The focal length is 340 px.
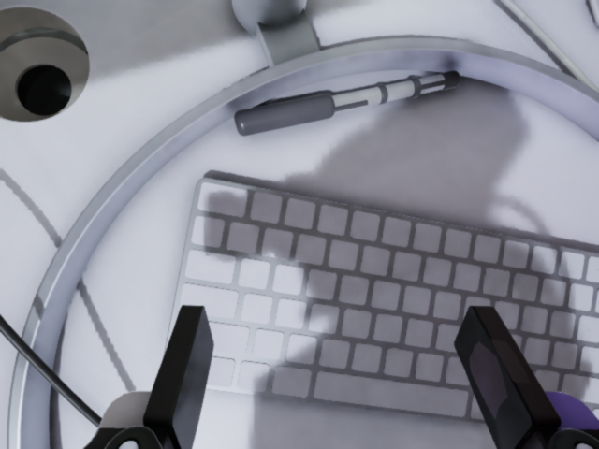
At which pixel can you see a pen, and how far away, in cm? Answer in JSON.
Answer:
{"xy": [312, 105], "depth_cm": 19.1}

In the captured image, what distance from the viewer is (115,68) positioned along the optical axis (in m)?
0.193

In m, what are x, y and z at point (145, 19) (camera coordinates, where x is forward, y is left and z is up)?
(0.197, 0.088, 0.118)

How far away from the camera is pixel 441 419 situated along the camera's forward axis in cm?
20.6

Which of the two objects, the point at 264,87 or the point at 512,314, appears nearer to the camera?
the point at 264,87

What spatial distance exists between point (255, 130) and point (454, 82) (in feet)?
0.412

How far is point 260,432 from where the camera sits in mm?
192

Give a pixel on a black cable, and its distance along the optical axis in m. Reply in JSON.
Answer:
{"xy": [94, 417], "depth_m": 0.161}

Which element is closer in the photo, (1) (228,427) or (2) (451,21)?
(1) (228,427)

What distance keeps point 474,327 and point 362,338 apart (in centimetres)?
9.3

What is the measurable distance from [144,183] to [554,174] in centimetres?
25.5

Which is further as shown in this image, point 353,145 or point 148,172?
point 353,145

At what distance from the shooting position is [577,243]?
224 mm

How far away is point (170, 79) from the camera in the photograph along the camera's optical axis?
0.645ft

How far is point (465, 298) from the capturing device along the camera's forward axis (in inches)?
8.01

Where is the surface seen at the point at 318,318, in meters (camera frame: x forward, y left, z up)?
(0.192, -0.011, -0.053)

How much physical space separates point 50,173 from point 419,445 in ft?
0.856

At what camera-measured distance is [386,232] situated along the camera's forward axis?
197 mm

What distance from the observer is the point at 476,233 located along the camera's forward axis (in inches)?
8.06
